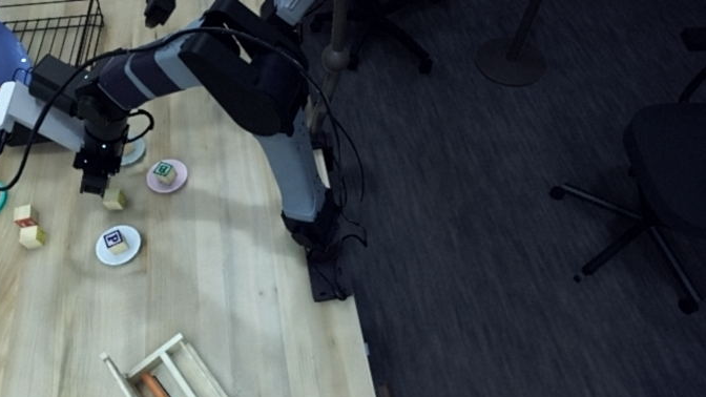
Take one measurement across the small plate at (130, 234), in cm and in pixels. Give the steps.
Physical size ≈ 8.0 cm
Edge pixels: (102, 261), (134, 229)
Size in pixels = √((134 - 102)² + (261 - 229)²) = 45 px
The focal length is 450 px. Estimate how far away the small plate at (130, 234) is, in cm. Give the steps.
Depth = focal length · physical size / size in pixels = 450 · 8.0 / 45 = 80.0 cm
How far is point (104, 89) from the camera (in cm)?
56.2
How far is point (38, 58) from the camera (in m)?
1.091
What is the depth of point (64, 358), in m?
0.738
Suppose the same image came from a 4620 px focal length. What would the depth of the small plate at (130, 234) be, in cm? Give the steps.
Depth = focal length · physical size / size in pixels = 4620 · 8.0 / 45 = 821.3 cm
